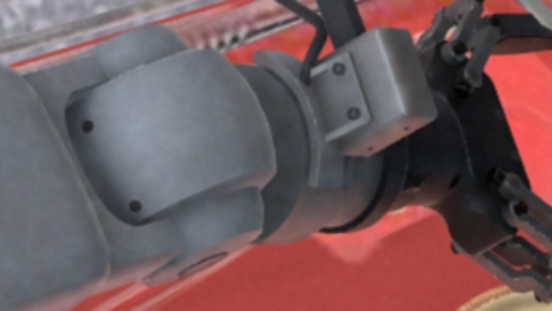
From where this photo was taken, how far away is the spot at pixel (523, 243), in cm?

185 cm

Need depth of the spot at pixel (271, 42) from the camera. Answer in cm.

197 cm

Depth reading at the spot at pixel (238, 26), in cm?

194 cm

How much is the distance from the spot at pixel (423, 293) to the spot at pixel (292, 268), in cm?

7 cm

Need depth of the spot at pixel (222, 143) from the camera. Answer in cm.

166 cm

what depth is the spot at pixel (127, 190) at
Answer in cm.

166 cm

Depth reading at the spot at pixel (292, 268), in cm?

221 cm

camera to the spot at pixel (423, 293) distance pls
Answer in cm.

220 cm

